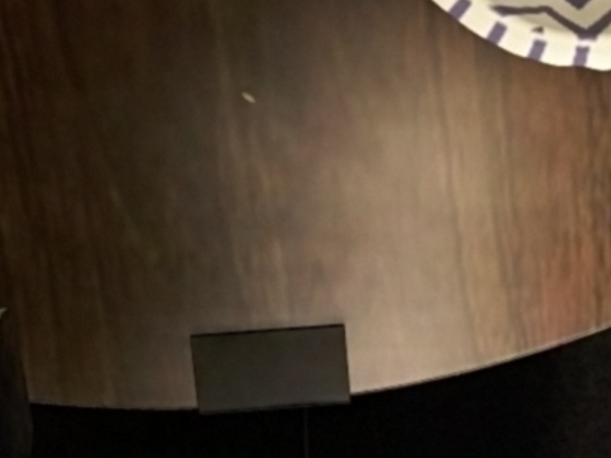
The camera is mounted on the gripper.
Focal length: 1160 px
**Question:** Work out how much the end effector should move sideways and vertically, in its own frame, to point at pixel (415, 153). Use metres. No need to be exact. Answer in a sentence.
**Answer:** Aligning the claw with pixel (415, 153) in gripper coordinates takes 0.02 m right and 0.07 m down.

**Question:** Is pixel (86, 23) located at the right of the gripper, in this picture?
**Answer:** no

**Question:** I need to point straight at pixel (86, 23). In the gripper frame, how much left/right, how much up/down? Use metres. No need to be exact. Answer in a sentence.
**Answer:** To center pixel (86, 23) on the tool axis, the gripper moves 0.08 m left and 0.03 m down.

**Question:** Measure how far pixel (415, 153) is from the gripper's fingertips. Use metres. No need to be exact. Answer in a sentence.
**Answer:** Pixel (415, 153) is located 0.22 m from the end effector's fingertips.

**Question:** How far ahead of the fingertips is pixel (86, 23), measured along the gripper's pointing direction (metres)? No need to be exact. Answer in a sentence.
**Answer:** The forward distance from the fingertips along the approach axis to pixel (86, 23) is 0.21 m.

